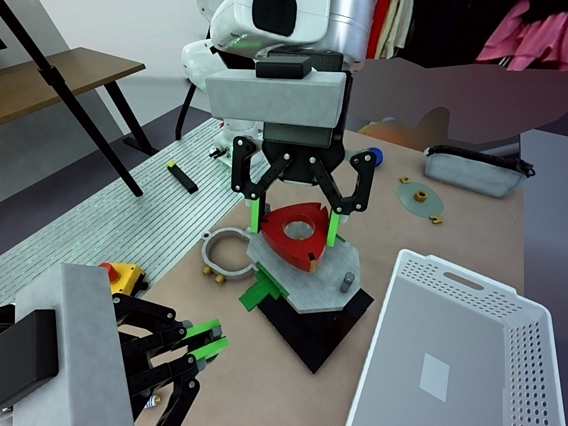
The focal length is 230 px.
### Could you check if the spot at 468,273 is closer to the camera than 50cm? Yes or no?
yes

### How far from the camera would you say the white basket @ 433,329 is? Answer in a sentence.
The camera is separated from the white basket @ 433,329 by 39.1cm.

### Camera-to-grey pencil case @ 454,164 range? Answer in a sentence.
The grey pencil case @ 454,164 is at a depth of 58.8cm.

### From where this photo was taken, how far away is the cover @ 424,197? Answer in a sentence.
The distance between the lens and the cover @ 424,197 is 56.4cm.

### From where this photo was taken, how far away is the spot at 415,177? Answer in a sentence.
The distance from the camera to the spot at 415,177 comes out to 63.7cm.

### Estimate the distance that separates the white basket @ 433,329 and the housing @ 207,245. Answer in a sentence.
The estimated distance from the housing @ 207,245 to the white basket @ 433,329 is 45.0cm.

